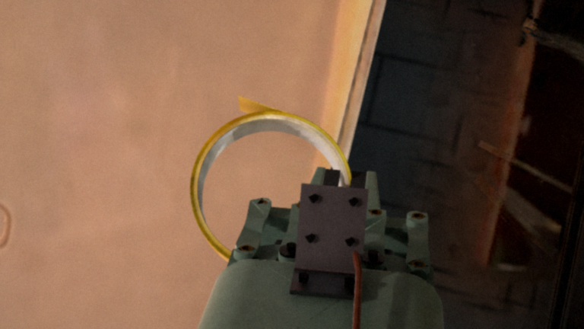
> Which one is farther, camera-wise: the yellow tape roll @ (289,123) or the spot at pixel (233,279)? Reply in plain English.
I think the yellow tape roll @ (289,123).
> At what distance from the camera does the spot at pixel (303,289) appear? (in cm) Reply in plain English.
Depth: 43 cm.
> Estimate the distance from the camera to the spot at pixel (256,287). (in cm) Reply in plain English.
Depth: 44 cm.
> How far off is the spot at pixel (22,164) from whoever took this picture? (in cm) Reply in plain English.
Roughly 70 cm from the viewpoint.
